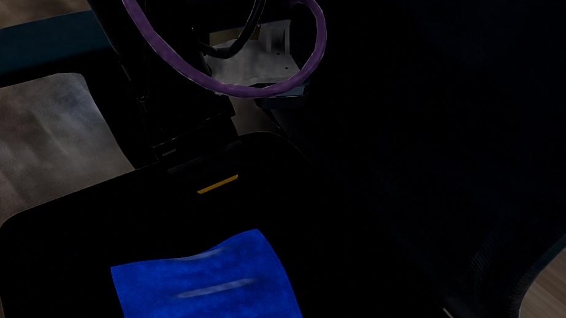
Camera distance of the surface at x=243, y=281?
74.0 centimeters
Compare the depth of the surface at x=473, y=233 and the surface at x=395, y=215. Which is farther?
the surface at x=395, y=215
The surface at x=225, y=234 — depth?
79.5 centimeters
Figure out whether the surface at x=455, y=225 or the surface at x=548, y=154 is nearer the camera.
the surface at x=548, y=154
Compute the depth of the surface at x=118, y=184 in camera coordinates.
83.1 centimeters
